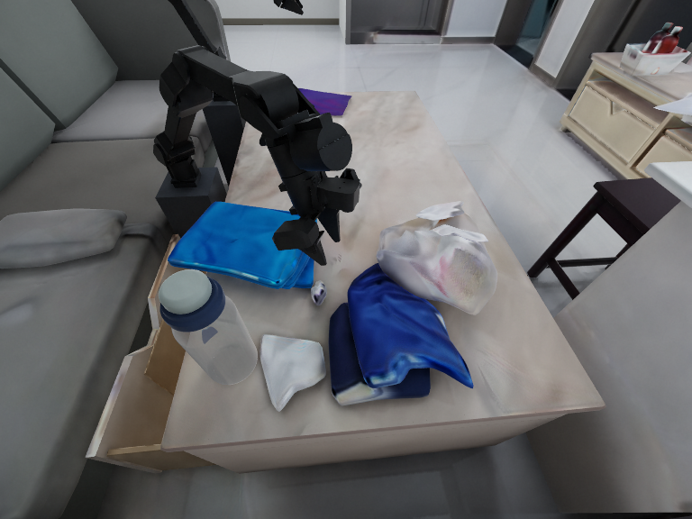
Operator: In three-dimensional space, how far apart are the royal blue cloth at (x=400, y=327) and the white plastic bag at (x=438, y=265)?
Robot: 5.1 in
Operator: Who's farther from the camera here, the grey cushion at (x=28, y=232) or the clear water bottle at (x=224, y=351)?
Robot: the grey cushion
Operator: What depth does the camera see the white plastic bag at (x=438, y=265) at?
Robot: 20.9 in
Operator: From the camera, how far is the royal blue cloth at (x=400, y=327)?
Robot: 19.4 in
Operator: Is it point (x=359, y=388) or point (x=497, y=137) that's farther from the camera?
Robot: point (x=497, y=137)
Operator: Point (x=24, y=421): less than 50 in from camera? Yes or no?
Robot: yes
